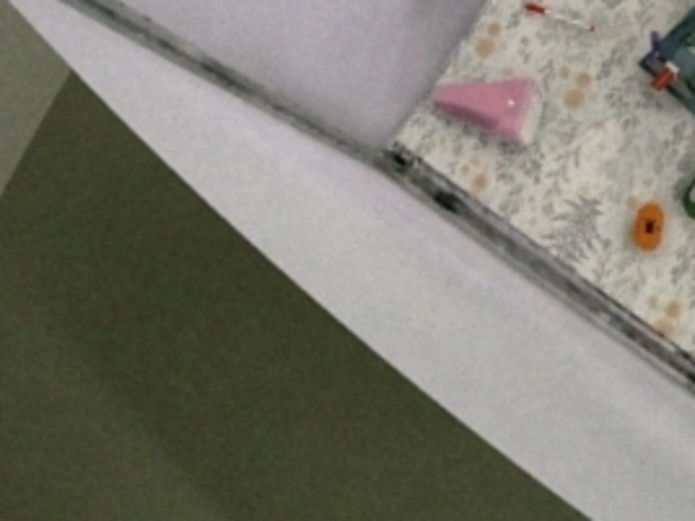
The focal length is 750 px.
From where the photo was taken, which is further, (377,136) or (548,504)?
(548,504)

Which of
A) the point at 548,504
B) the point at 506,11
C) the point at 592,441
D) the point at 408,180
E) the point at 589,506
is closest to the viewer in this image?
the point at 589,506

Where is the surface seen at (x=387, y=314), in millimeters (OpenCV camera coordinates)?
(23, 31, 429)

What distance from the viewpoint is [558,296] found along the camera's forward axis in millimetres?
1276

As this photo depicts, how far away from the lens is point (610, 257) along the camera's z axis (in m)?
1.20

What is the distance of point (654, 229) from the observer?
113.2cm

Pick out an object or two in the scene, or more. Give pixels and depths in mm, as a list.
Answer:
- pink wedge-shaped box [470,102]: 1272 mm

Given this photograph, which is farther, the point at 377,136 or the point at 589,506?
the point at 377,136

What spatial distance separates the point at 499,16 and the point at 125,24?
79.2cm

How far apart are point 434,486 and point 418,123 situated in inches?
45.30

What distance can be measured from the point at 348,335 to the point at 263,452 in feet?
1.59

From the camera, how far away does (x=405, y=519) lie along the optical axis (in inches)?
83.01

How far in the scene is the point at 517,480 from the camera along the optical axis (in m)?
1.98

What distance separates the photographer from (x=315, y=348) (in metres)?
2.29

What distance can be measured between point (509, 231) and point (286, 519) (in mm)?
1399

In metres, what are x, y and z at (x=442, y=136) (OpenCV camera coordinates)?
(0.173, -0.228, 1.354)

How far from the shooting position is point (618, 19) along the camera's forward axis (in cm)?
122.4

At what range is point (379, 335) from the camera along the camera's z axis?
37.9 cm
